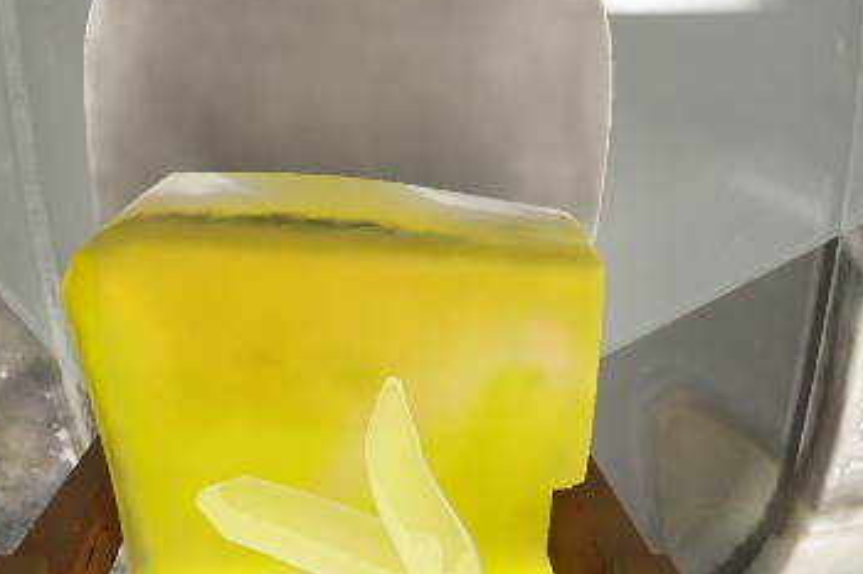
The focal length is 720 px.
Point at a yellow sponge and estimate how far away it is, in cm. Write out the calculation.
Pixel: (287, 388)
Edge pixels: (113, 482), (576, 482)
Span in the image = 576 - 113 = 463 px
Physical span ~ 6.9 cm
Distance from the camera = focal length * physical span / span in the image = 720 * 6.9 / 463 = 10.7 cm
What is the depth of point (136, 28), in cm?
15.2
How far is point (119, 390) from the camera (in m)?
0.101
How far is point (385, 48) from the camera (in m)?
0.153
